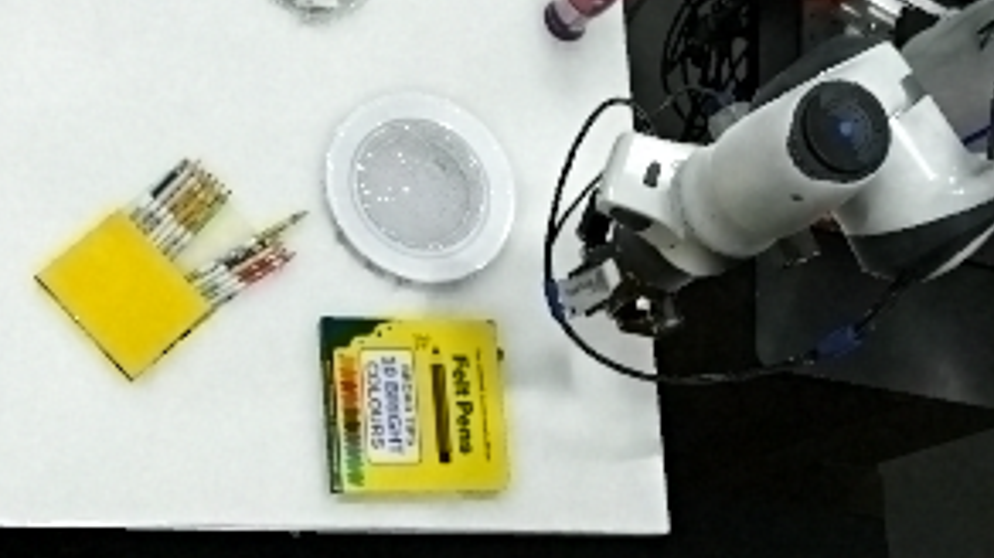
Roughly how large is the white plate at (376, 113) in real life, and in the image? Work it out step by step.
Physical size ~ 19.1 cm
Opposite edges: (376, 98), (466, 278)
Size in the image = sqrt((466 - 376)**2 + (278 - 98)**2) = 201 px
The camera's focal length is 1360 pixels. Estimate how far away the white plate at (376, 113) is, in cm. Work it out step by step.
Depth = focal length * physical size / size in the image = 1360 * 19.1 / 201 = 129.2 cm
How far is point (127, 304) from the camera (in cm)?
117.1
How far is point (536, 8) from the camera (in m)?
1.368
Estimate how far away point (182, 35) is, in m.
1.251
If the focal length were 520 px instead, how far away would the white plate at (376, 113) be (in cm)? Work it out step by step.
Depth = focal length * physical size / size in the image = 520 * 19.1 / 201 = 49.4 cm
